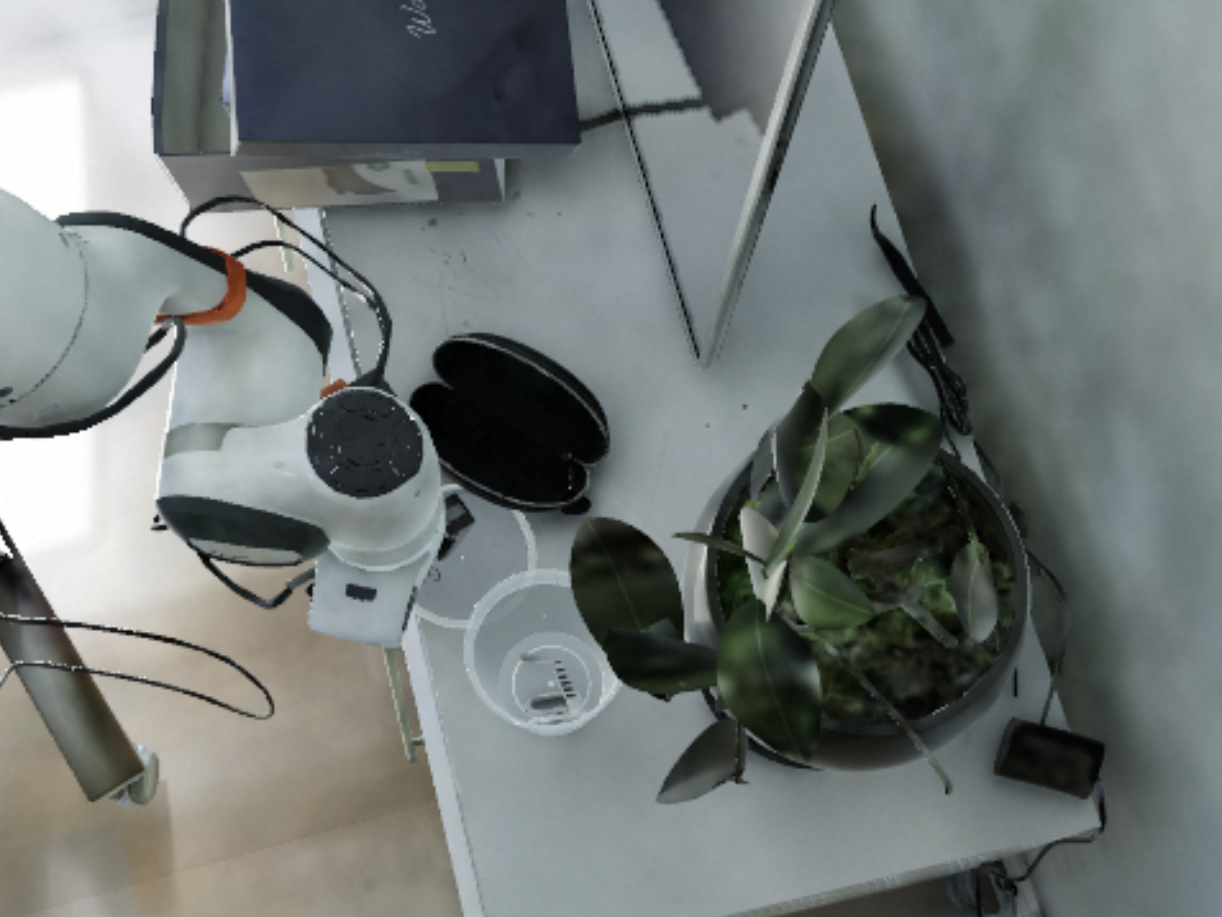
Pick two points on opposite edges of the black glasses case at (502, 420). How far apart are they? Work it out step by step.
Physical span ~ 14.9 cm
Endpoints: (428, 383), (592, 465)
Span in pixels = sqrt((592 - 428)**2 + (465 - 383)**2) = 183 px
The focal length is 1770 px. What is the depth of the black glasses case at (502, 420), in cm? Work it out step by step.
Depth = focal length * physical span / span in pixels = 1770 * 14.9 / 183 = 144.1 cm
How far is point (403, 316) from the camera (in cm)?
147.6
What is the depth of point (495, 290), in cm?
147.7
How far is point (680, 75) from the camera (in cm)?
122.6
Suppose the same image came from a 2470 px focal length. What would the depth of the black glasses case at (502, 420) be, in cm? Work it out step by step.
Depth = focal length * physical span / span in pixels = 2470 * 14.9 / 183 = 201.1 cm
